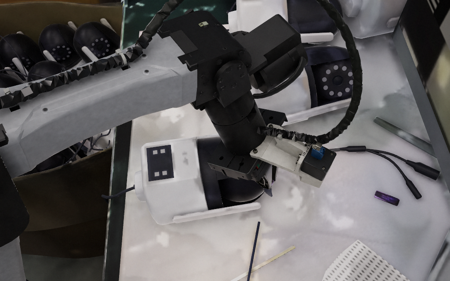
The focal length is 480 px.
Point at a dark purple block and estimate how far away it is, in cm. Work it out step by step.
Position in the image: (392, 201)
Opposite edges: (375, 193), (398, 202)
Size in pixels = sqrt((398 - 375)**2 + (202 - 193)**2) = 25 px
Real size ~ 3.9 cm
Distance = focal length * real size / size in pixels = 480 * 3.9 / 25 = 74.9 cm
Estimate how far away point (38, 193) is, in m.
1.098
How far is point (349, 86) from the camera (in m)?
0.791
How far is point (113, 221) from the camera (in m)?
0.802
